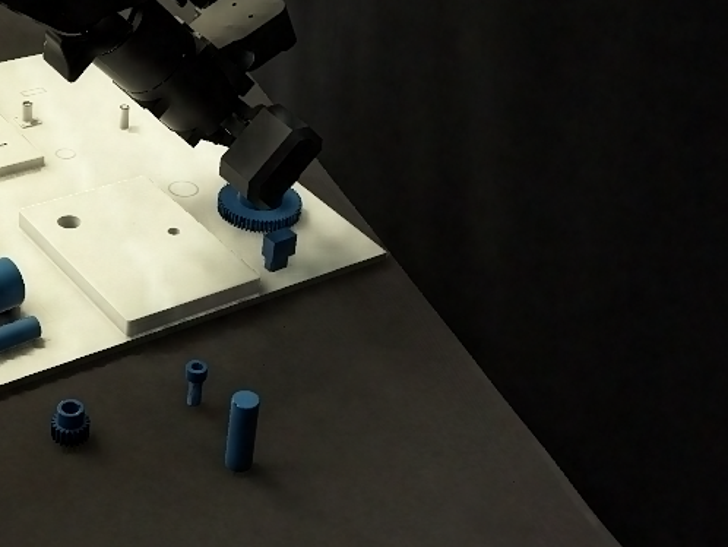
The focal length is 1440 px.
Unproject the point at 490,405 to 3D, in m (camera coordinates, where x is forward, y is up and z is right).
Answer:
(0.924, -0.084, 0.080)

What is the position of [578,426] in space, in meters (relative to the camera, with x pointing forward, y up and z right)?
(1.509, -0.158, 0.222)

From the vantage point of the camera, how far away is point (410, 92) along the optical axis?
1761mm

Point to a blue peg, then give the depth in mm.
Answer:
(247, 404), 814 mm

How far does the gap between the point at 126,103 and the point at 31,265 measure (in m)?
0.248

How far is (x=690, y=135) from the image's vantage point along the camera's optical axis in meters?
1.281

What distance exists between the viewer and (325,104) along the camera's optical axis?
198.5cm

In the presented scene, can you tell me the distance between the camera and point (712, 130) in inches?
49.39

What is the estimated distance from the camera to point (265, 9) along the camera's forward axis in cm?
94.8

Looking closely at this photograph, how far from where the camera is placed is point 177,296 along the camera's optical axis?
94.0 cm

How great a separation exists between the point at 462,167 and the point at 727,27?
497 mm

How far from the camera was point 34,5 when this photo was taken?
2.668 feet

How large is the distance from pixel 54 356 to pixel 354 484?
207 mm

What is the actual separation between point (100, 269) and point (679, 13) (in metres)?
0.597

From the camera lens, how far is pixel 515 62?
5.009 feet
